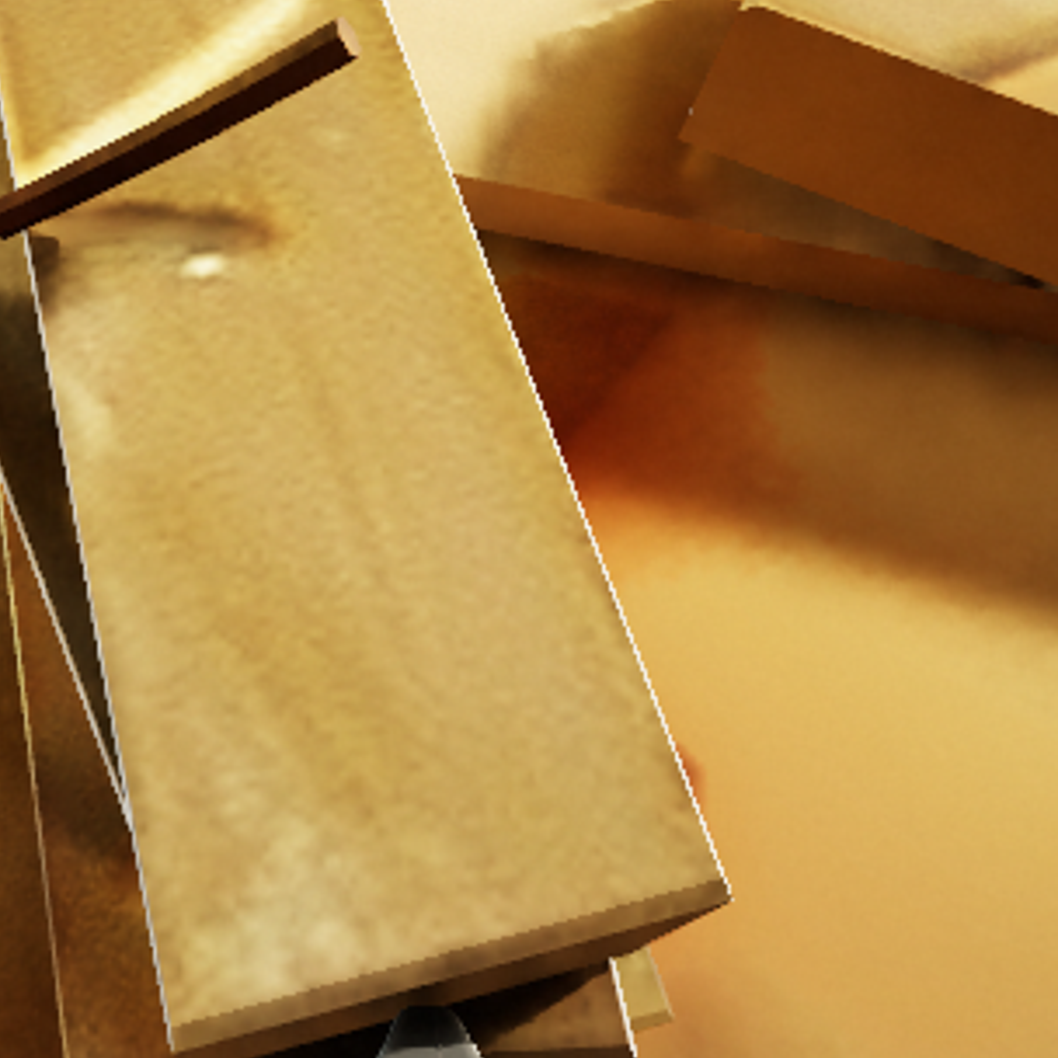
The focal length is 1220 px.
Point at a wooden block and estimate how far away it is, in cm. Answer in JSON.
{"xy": [290, 770], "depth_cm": 9.6}
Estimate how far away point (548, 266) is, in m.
0.268
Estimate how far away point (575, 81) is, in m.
0.271
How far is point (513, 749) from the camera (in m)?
0.097
